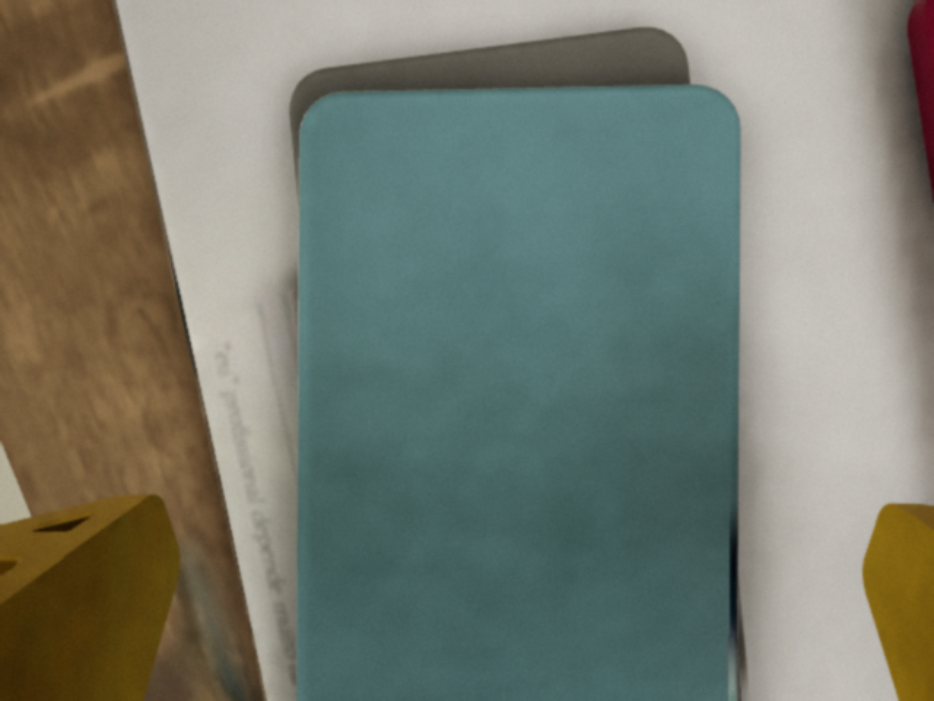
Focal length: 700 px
**Question:** What side-to-side motion aligns the claw with point 892,6? Give it in mm.
**Answer:** 70 right

**Question:** What side-to-side motion aligns the claw with point 174,392? Give it in mm.
**Answer:** 77 left

**Question:** What side-to-side motion aligns the claw with point 790,9? Give it in mm.
**Answer:** 51 right

**Question:** What's the approach distance from the fingertips to point 892,6? Give it in mm. Number only.
**Answer:** 80

**Question:** Project the fingertip-to-point 790,9 vector onto the approach axis: how long is it? Give it in mm. Number only.
**Answer:** 80

**Question:** What advance is still needed to bring the fingertips level with point 174,392? Give it in mm. Number only.
**Answer:** 60

